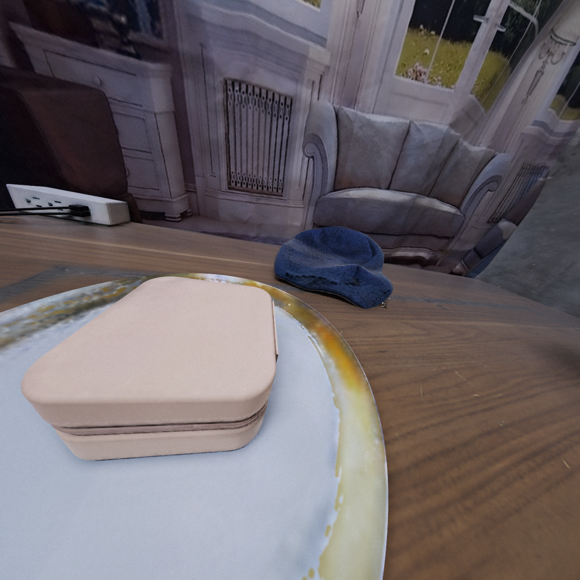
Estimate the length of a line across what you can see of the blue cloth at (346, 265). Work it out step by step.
Physical size ≈ 21.1 cm
Edges: (283, 244), (389, 279)
Size in the image = √((389 - 283)² + (279 - 244)²) = 112 px
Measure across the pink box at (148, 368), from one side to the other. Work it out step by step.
Physical size ≈ 9.8 cm
Edges: (143, 282), (155, 455)
Size in the image = √((155 - 143)² + (455 - 282)²) = 173 px
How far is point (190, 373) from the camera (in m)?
0.07
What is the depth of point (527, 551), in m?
0.09
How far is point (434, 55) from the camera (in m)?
0.37
